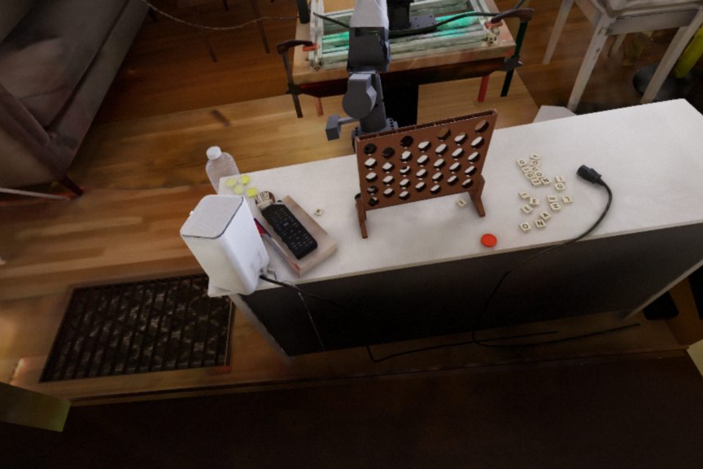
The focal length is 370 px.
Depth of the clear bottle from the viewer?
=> 778mm
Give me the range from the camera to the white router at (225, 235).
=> 625mm
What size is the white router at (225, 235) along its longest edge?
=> 206mm
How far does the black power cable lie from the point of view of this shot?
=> 810mm
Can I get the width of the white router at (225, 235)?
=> 135mm
